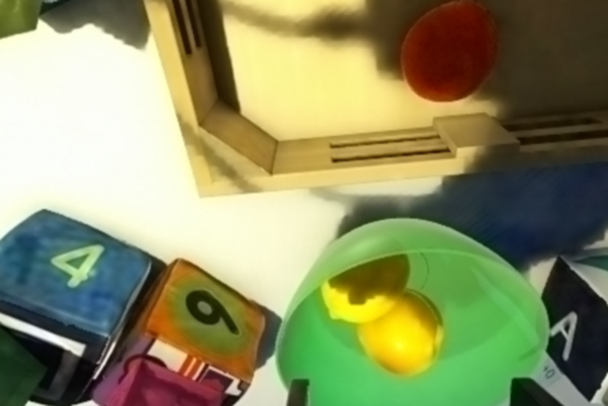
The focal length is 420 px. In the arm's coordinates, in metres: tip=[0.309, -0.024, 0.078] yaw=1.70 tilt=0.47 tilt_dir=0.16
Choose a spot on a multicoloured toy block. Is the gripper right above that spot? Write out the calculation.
Multicoloured toy block: at (187, 344)
Where the gripper would land: (374, 253)
Offset right in the picture ~ -0.109 m
Offset up in the picture ~ -0.043 m
Picture right, in the arm's axes = (cos(yaw), sin(yaw)) = (cos(1.70), sin(1.70)) = (-0.129, 0.992)
Picture up, in the arm's axes = (-sin(yaw), cos(yaw)) = (-0.992, -0.129)
Move = offset right * picture right + offset up * picture up = -0.109 * (-0.129, 0.992) + (-0.043) * (-0.992, -0.129) = (0.057, -0.103) m
Goal = tip + move = (0.309, -0.024) + (0.057, -0.103) = (0.366, -0.127) m
Length of the move = sqrt(0.057**2 + (-0.103)**2) = 0.118 m
Lined up (within 0.02 m)? 0.118 >= 0.02, so no
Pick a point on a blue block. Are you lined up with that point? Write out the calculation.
Blue block: at (69, 276)
Where the gripper would land: (374, 253)
Offset right in the picture ~ -0.177 m
Offset up in the picture ~ -0.009 m
Picture right, in the arm's axes = (cos(yaw), sin(yaw)) = (cos(1.70), sin(1.70)) = (-0.129, 0.992)
Picture up, in the arm's axes = (-sin(yaw), cos(yaw)) = (-0.992, -0.129)
Move = offset right * picture right + offset up * picture up = -0.177 * (-0.129, 0.992) + (-0.009) * (-0.992, -0.129) = (0.032, -0.174) m
Goal = tip + move = (0.309, -0.024) + (0.032, -0.174) = (0.341, -0.198) m
Length of the move = sqrt(0.032**2 + (-0.174)**2) = 0.177 m
Lined up (within 0.02 m)? 0.177 >= 0.02, so no
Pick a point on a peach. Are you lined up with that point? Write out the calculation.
Peach: at (415, 333)
Where the gripper would land: (374, 253)
Offset right in the picture ~ 0.028 m
Offset up in the picture ~ -0.050 m
Picture right, in the arm's axes = (cos(yaw), sin(yaw)) = (cos(1.70), sin(1.70)) = (-0.129, 0.992)
Picture up, in the arm's axes = (-sin(yaw), cos(yaw)) = (-0.992, -0.129)
Move = offset right * picture right + offset up * picture up = 0.028 * (-0.129, 0.992) + (-0.050) * (-0.992, -0.129) = (0.046, 0.034) m
Goal = tip + move = (0.309, -0.024) + (0.046, 0.034) = (0.355, 0.010) m
Length of the move = sqrt(0.046**2 + 0.034**2) = 0.057 m
Lined up (within 0.02 m)? 0.057 >= 0.02, so no
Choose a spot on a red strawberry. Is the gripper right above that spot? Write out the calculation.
Red strawberry: at (463, 46)
Where the gripper would land: (374, 253)
Offset right in the picture ~ 0.030 m
Offset up in the picture ~ 0.110 m
Picture right, in the arm's axes = (cos(yaw), sin(yaw)) = (cos(1.70), sin(1.70)) = (-0.129, 0.992)
Picture up, in the arm's axes = (-sin(yaw), cos(yaw)) = (-0.992, -0.129)
Move = offset right * picture right + offset up * picture up = 0.030 * (-0.129, 0.992) + 0.110 * (-0.992, -0.129) = (-0.113, 0.016) m
Goal = tip + move = (0.309, -0.024) + (-0.113, 0.016) = (0.196, -0.008) m
Length of the move = sqrt((-0.113)**2 + 0.016**2) = 0.114 m
Lined up (within 0.02 m)? 0.114 >= 0.02, so no
